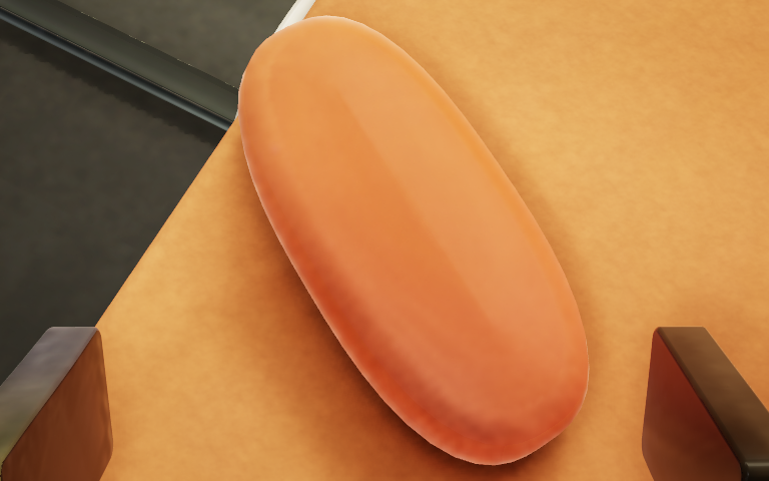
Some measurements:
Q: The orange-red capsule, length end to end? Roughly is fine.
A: 3 in or so.
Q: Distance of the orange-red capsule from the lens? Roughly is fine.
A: Roughly 6 in from the viewpoint.
